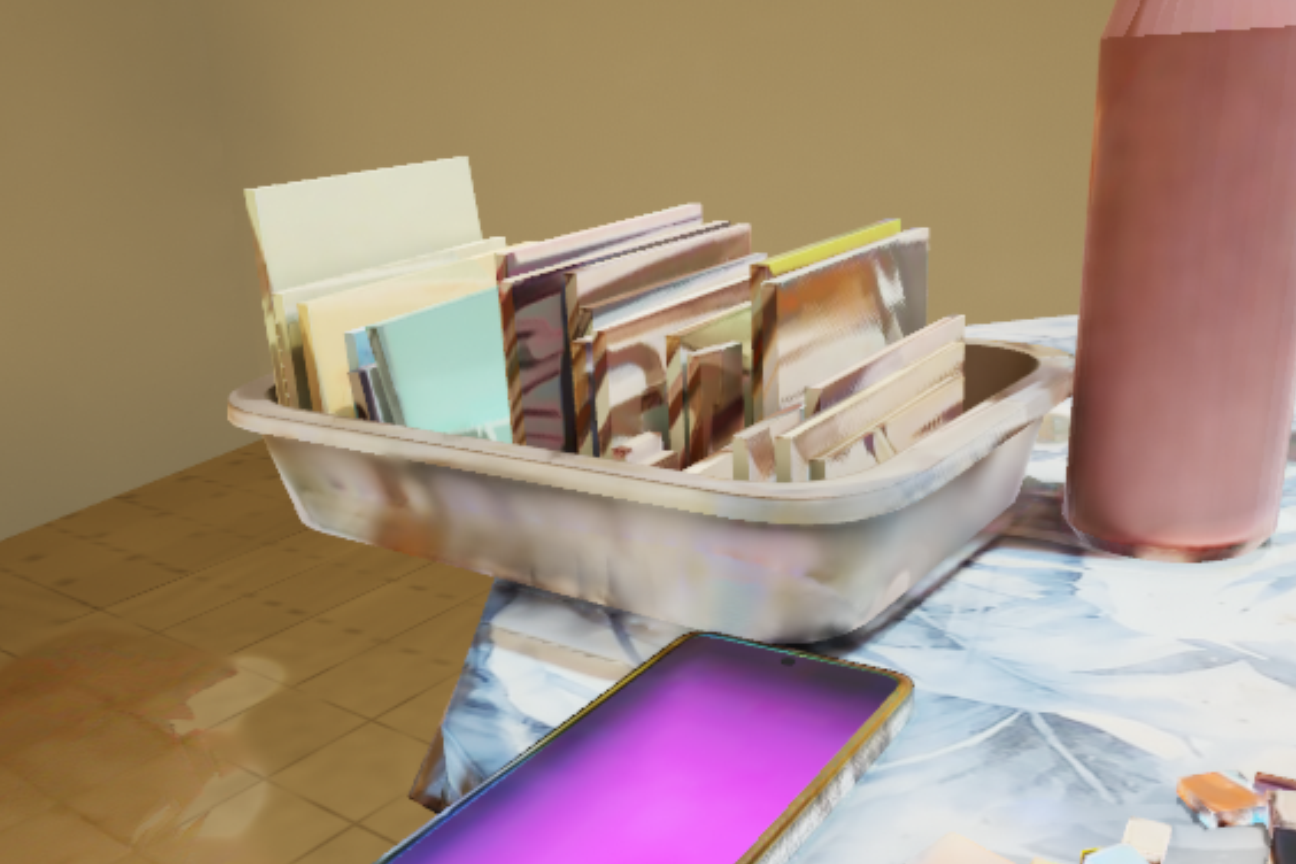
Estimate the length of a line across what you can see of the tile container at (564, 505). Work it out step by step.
Real size ≈ 31.3 cm
Opposite edges: (301, 519), (1022, 483)
Apparent size = sqrt((1022 - 301)^2 + (519 - 483)^2) = 722 px
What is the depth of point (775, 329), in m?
0.421
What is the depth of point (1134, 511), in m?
0.467
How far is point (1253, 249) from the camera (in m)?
0.422
